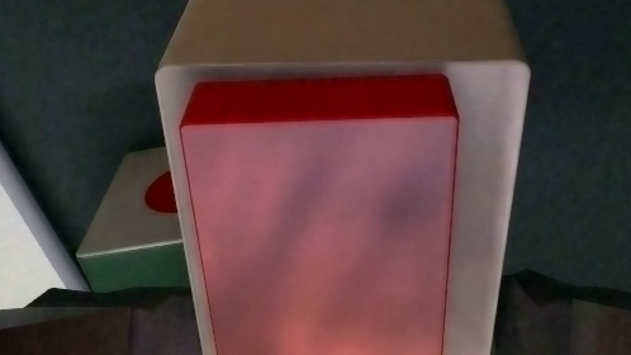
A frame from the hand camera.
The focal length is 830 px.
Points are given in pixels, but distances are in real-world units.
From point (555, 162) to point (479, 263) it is ninety millimetres.
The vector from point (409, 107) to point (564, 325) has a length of twenty-nine millimetres.
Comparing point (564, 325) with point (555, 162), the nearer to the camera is point (564, 325).
